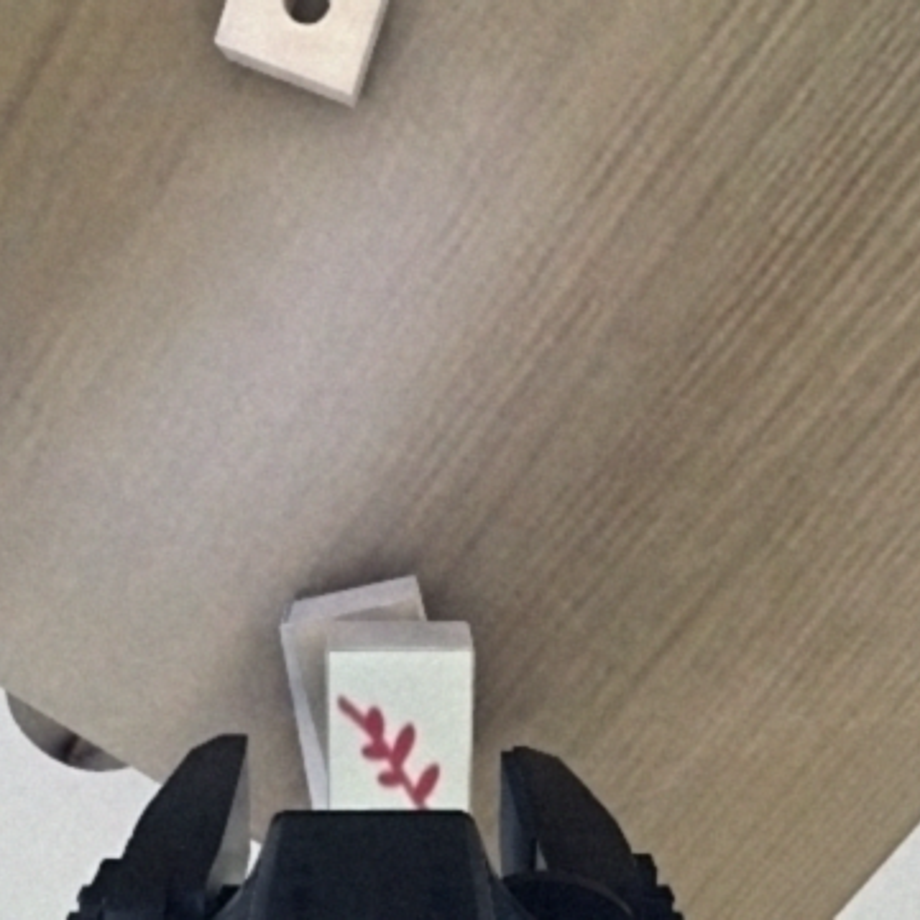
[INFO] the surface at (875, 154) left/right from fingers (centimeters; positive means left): -11.2
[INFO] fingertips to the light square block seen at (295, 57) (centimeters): 15.3
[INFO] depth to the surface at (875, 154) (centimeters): 20.5
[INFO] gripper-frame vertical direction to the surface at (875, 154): up
